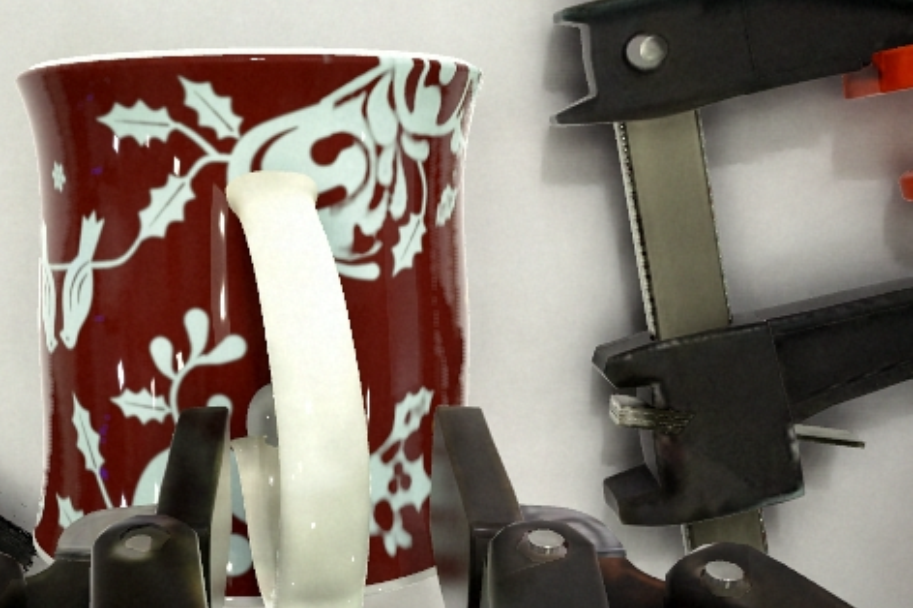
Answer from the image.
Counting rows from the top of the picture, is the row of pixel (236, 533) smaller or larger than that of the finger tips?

larger

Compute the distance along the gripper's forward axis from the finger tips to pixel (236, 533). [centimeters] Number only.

1.1

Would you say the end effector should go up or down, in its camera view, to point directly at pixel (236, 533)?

down

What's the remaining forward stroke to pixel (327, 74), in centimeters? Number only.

2.8

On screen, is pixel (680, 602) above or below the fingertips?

below

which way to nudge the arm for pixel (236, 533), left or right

left

